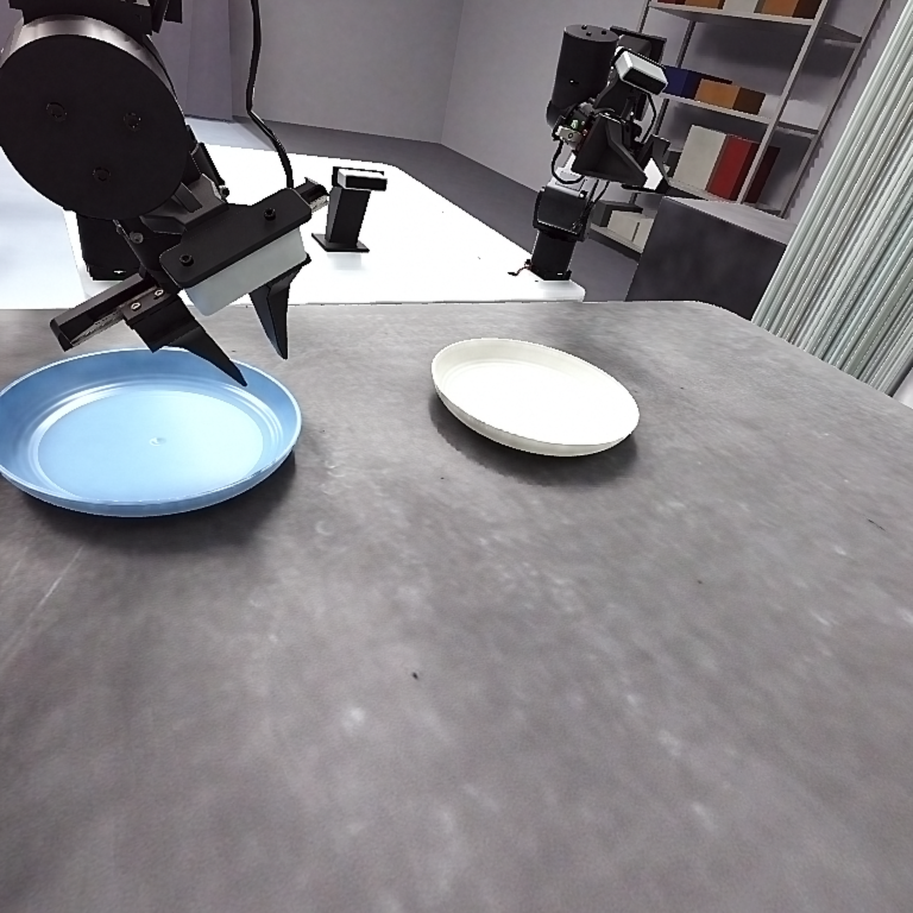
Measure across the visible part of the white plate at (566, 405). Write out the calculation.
Physical size ≈ 19.7 cm
Edge pixels: (431, 372), (637, 424)
Size in pixels = √((637 - 431)² + (424 - 372)²) = 212 px
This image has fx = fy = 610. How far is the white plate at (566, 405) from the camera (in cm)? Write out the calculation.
Depth = focal length · physical size / size in pixels = 610 · 19.7 / 212 = 56.7 cm
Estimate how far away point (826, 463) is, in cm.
62.4
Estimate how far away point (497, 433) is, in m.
0.50
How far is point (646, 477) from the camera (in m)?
0.53
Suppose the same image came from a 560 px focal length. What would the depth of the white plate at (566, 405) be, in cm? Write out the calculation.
Depth = focal length · physical size / size in pixels = 560 · 19.7 / 212 = 52.0 cm
